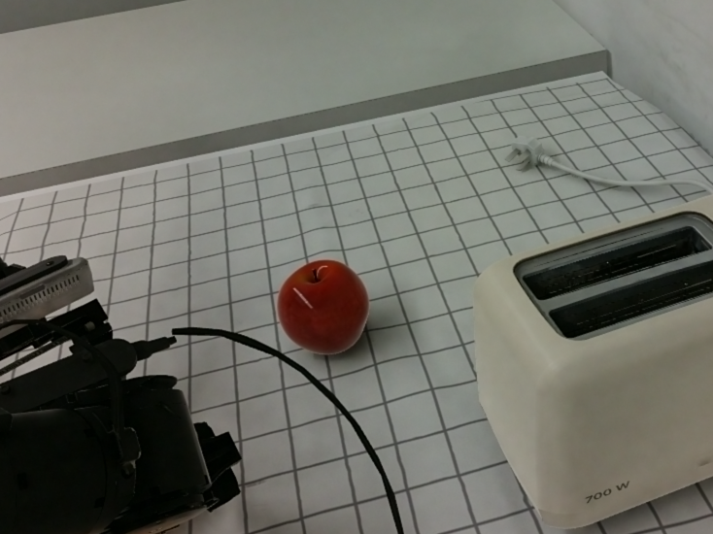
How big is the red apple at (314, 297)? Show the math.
Actual size ≈ 8.1 cm
Edges: (291, 274), (357, 340)
Size in the image = √((357 - 291)² + (340 - 274)²) = 93 px
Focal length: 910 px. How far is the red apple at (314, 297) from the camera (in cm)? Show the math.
Depth = focal length · actual size / size in the image = 910 · 8.1 / 93 = 79.3 cm
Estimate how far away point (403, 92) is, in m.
1.226
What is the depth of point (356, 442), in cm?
71.4
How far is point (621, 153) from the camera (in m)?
1.052
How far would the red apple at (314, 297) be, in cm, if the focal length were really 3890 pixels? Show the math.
Depth = focal length · actual size / size in the image = 3890 · 8.1 / 93 = 338.8 cm
